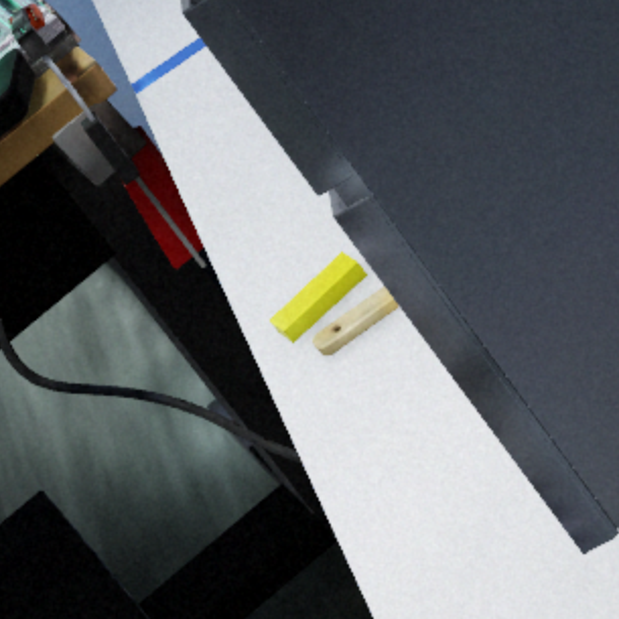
**Question:** Depth difference? the spot at (78,595) vs. the spot at (254,224). (in m) Roughly is fine.
**Answer:** 0.8

**Question:** Is it the case that the spot at (244,392) is closer to the camera than the wooden spatula @ (329,335)? True or false?
**Answer:** false

**Question:** Distance of the spot at (31,522) from the lens (m)? Roughly is fine.
**Answer:** 3.5

**Question:** Need to know if the spot at (216,380) is further from the camera than the spot at (175,118). True or false?
**Answer:** true

**Question:** Work out how far the spot at (82,567) is from the camera's viewpoint. (in m) Roughly is fine.
**Answer:** 3.4

**Question:** Please estimate how far the wooden spatula @ (329,335) lies from the spot at (254,224). (in m) Roughly is fine.
**Answer:** 0.2

**Question:** How far would I have to move to get from the spot at (175,118) to the spot at (78,595) in a straight line (m)? Roughly is fine.
**Answer:** 0.7

